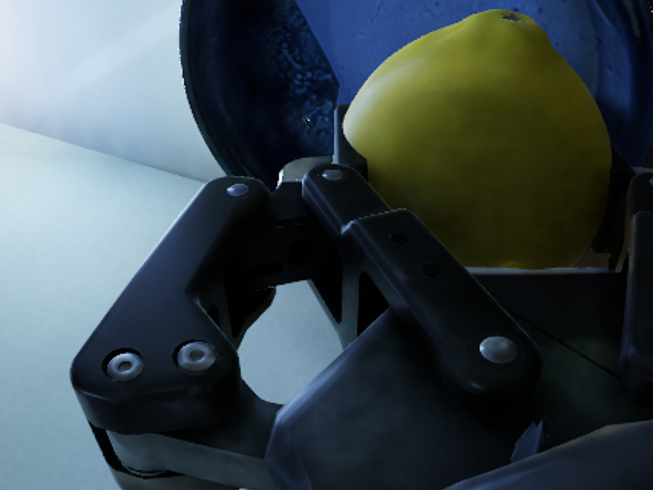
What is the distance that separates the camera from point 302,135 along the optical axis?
0.939ft

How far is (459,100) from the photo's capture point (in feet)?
0.391

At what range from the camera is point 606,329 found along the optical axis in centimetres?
8.7

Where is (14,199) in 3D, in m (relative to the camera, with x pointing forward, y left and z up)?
(0.336, 0.184, 0.024)

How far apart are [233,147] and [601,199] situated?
0.561ft

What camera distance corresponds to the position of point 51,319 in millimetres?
270

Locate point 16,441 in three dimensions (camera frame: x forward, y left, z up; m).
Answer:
(0.218, 0.122, -0.079)

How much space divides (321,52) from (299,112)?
0.030 meters

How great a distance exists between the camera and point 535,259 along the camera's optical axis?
5.00 inches

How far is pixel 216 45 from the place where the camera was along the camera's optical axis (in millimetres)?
239

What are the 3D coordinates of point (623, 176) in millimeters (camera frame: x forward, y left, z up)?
(129, -67, 15)

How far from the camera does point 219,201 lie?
0.114 meters

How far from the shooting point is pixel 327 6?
256 millimetres

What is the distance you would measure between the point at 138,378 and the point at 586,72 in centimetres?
21.6

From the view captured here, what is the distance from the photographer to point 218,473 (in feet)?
0.272
